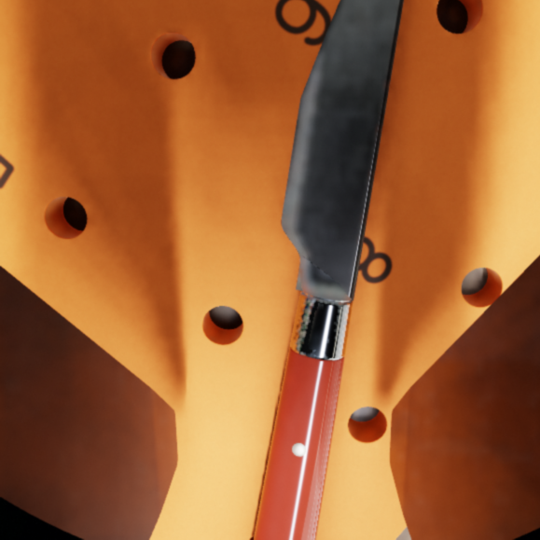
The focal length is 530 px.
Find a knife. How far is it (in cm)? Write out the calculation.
Location: (362, 59)
Edge pixels: (285, 233), (362, 246)
Apparent size = sqrt((362 - 285)^2 + (246 - 233)^2) = 78 px
Physical size: about 1.6 cm
Depth = focal length * physical size / apparent size = 530 * 1.6 / 78 = 10.9 cm
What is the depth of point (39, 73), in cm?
10.4
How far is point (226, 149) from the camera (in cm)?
10.8
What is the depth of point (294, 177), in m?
0.108
